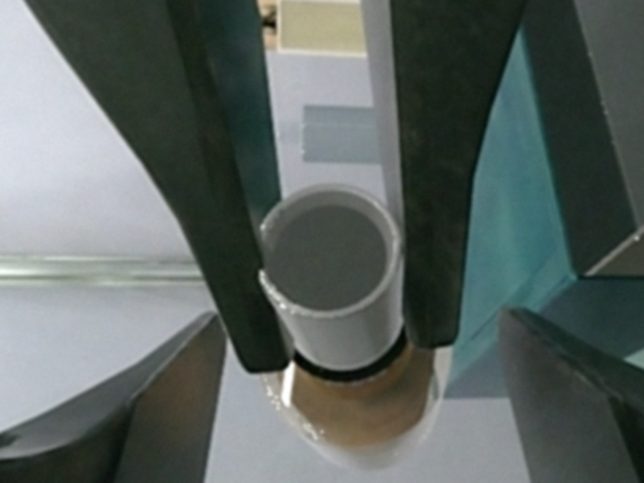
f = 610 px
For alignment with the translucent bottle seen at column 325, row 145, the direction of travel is left.
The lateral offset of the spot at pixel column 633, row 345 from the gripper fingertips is 13.0 centimetres right.
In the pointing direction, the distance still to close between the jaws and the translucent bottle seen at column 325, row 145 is 22.9 centimetres.
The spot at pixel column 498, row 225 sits 16.6 centimetres from the gripper's fingertips.
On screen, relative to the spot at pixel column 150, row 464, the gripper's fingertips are higher.
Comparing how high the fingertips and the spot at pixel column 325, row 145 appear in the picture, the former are lower.
